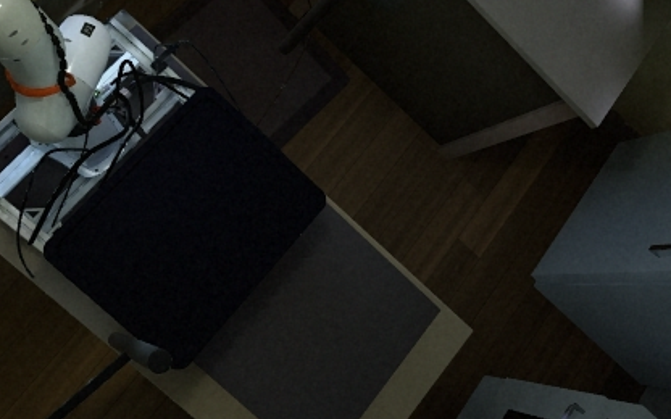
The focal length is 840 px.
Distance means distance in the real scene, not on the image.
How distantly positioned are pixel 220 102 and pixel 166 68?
0.669ft

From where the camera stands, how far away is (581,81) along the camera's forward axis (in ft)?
7.961

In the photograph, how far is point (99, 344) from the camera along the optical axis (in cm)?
281.2

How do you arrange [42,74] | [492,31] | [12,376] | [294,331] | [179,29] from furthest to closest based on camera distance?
[179,29], [12,376], [492,31], [294,331], [42,74]

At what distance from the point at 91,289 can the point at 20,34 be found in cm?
60.4

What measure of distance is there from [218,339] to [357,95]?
4.753 feet

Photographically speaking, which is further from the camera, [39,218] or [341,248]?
[341,248]

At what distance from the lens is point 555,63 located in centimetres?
240.2

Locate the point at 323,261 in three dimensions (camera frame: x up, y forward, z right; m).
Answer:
(-0.129, 2.099, -0.030)

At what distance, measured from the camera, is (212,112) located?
1876 millimetres

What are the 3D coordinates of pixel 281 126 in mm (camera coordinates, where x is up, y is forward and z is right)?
(304, 3075, -198)

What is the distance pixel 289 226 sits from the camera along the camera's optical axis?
1905 millimetres

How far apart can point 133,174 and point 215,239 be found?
0.733 feet

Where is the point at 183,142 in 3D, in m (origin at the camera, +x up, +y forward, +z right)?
(0.147, 1.848, -0.334)

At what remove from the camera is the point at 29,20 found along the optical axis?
4.408 ft

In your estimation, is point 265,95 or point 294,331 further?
point 265,95

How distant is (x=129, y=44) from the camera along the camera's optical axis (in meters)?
1.978

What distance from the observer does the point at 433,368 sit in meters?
2.164

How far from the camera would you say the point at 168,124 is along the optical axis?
72.20 inches

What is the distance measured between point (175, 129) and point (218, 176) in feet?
0.457

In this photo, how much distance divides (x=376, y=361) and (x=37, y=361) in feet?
4.047

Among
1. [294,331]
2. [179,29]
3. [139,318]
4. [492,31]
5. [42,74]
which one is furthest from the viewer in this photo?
[179,29]

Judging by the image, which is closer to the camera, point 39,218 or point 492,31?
point 39,218
